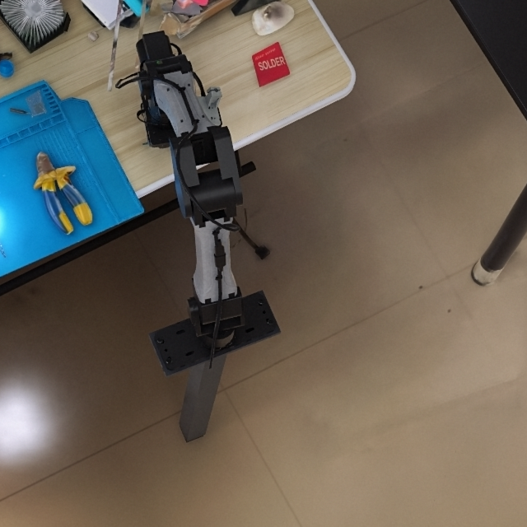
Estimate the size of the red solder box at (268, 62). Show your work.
Physical span: about 6.3 cm
Opposite edges: (263, 49), (275, 80)
Span in the image = sqrt((275 - 263)^2 + (80 - 49)^2) = 33 px
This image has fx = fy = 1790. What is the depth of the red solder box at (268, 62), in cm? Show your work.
Distance from the camera = focal length * physical span / span in the image = 1790 * 6.3 / 33 = 341.7 cm
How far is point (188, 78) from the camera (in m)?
2.81
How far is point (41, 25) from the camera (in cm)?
316.8
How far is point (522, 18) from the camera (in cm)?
324.2
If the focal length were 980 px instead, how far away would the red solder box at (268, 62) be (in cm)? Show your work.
Distance from the camera = focal length * physical span / span in the image = 980 * 6.3 / 33 = 187.1 cm
